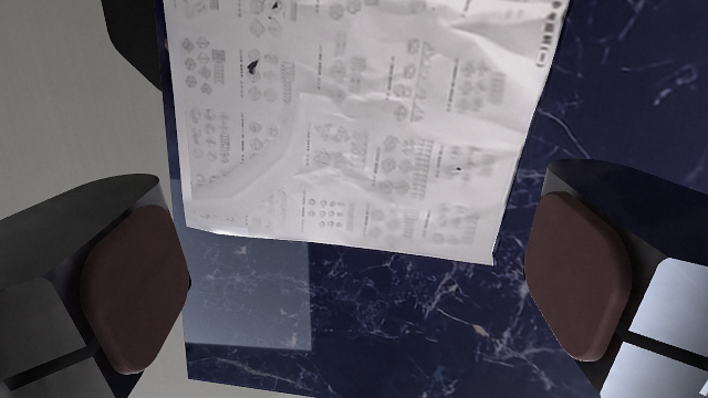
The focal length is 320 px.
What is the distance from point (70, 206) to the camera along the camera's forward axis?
7.1 centimetres

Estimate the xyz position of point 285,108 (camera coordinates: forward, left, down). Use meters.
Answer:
(0.265, 0.056, -0.074)

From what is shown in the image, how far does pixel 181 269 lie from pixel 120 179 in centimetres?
2.8

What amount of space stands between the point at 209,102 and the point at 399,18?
6.48 inches

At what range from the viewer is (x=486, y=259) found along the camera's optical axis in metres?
0.294

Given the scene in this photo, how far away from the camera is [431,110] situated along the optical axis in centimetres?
25.8

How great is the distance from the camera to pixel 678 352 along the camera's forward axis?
0.053m

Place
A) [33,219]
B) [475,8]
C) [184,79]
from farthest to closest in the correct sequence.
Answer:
[184,79]
[475,8]
[33,219]

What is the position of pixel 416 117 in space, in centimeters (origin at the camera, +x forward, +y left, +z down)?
(26.1, -5.1, -6.6)

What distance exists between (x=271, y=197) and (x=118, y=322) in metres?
0.236

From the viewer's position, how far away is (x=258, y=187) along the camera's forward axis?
0.952 ft

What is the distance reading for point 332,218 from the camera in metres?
0.295

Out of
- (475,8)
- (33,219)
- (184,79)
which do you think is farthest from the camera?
(184,79)

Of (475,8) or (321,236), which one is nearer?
(475,8)

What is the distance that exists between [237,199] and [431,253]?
7.33 inches

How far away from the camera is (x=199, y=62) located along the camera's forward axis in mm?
256

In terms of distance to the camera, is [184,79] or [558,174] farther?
[184,79]

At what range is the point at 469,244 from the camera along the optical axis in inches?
11.51

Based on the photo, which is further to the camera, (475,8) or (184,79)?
(184,79)

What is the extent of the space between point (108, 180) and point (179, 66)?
21.5cm

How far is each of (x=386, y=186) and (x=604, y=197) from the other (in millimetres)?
217

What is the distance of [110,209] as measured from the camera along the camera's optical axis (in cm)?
6.9

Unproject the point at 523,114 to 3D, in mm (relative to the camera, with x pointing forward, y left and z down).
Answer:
(254, -134, -67)
